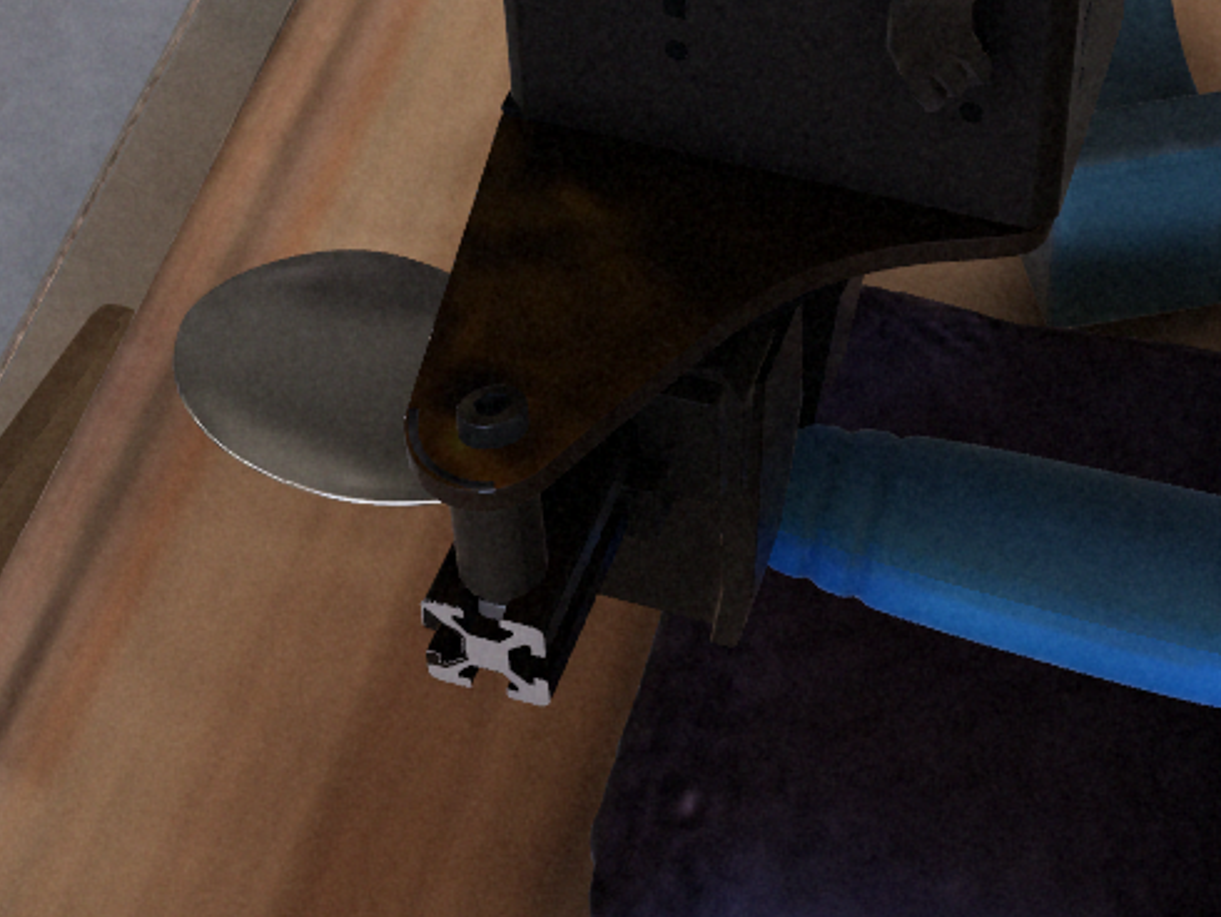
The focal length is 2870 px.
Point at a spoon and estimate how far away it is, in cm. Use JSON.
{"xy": [873, 494], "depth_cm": 27.7}
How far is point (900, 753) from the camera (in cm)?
30.3
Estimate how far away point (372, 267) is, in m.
0.299
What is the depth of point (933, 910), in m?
0.292
